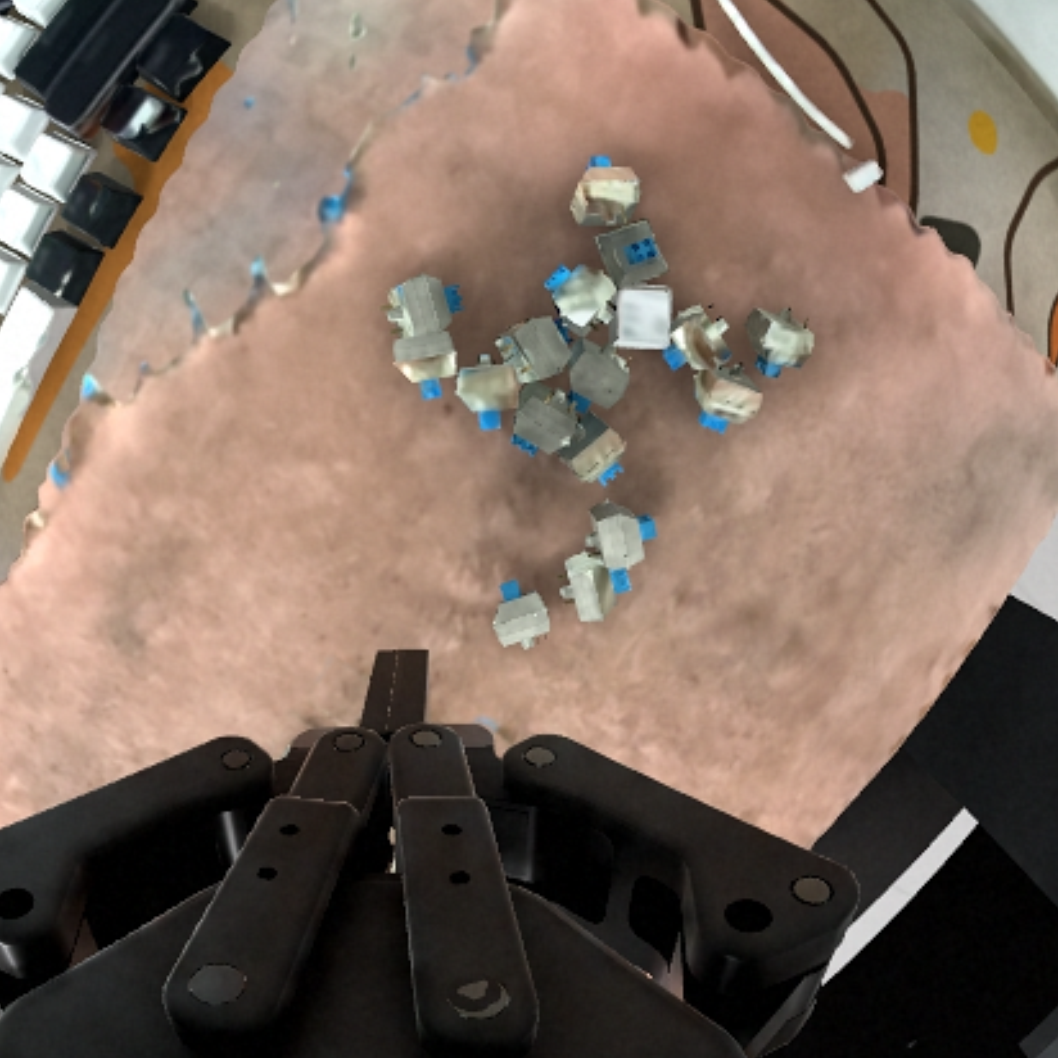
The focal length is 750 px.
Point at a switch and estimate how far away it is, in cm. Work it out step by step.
Position in the image: (602, 591)
Opposite edges: (565, 559), (615, 605)
Size in the image = sqrt((615 - 565)**2 + (605 - 559)**2) = 68 px
Physical size ~ 1.8 cm
Depth = focal length * physical size / size in the image = 750 * 1.8 / 68 = 19.9 cm
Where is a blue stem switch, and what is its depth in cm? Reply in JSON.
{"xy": [607, 206], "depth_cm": 16.0}
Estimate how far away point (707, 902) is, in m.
0.079
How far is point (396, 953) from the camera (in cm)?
7.6
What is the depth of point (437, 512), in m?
0.194
